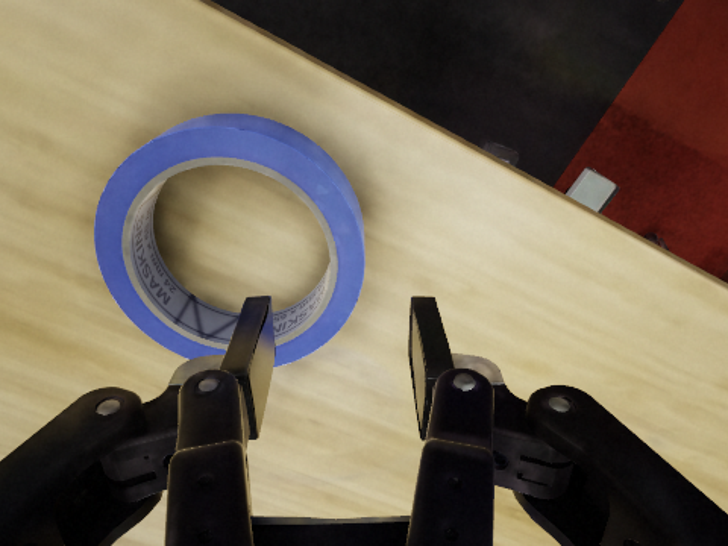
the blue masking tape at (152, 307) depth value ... 19.9cm
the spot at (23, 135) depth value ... 19.2cm
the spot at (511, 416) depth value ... 10.5cm
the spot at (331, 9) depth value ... 90.6cm
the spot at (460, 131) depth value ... 100.8cm
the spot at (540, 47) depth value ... 93.7cm
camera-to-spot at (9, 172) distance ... 19.9cm
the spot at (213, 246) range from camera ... 21.4cm
